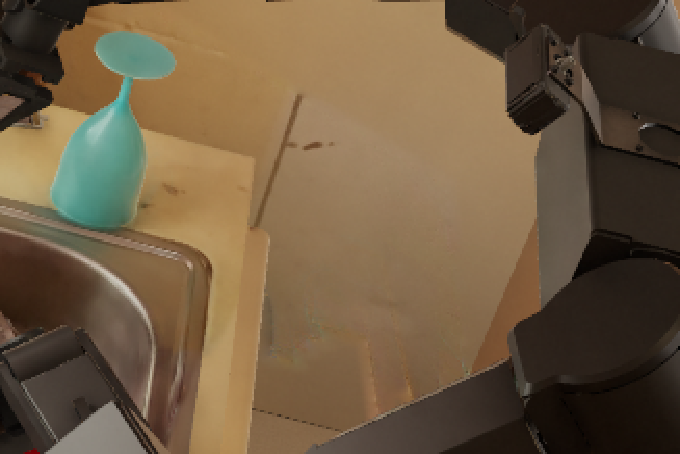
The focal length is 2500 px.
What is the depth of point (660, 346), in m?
1.650
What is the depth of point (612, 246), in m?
1.750
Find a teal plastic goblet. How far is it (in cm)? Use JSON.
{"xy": [113, 140], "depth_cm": 235.2}
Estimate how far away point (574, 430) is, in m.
1.700
